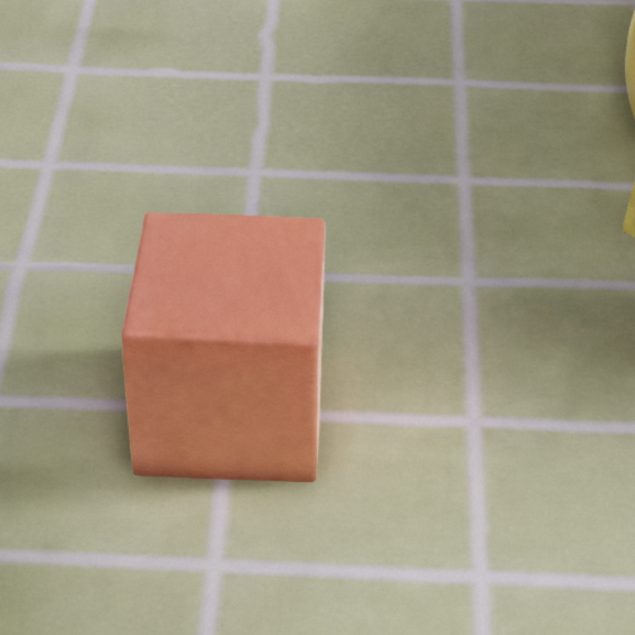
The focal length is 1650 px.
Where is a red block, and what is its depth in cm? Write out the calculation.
Location: (197, 385)
Edges: (217, 478), (225, 214)
Span in the image = √((225 - 217)² + (478 - 214)²) = 264 px
Physical span ≈ 4.9 cm
Distance from the camera = focal length · physical span / span in the image = 1650 · 4.9 / 264 = 30.6 cm
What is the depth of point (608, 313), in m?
0.34
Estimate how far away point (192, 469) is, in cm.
30.7
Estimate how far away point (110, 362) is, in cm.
33.0
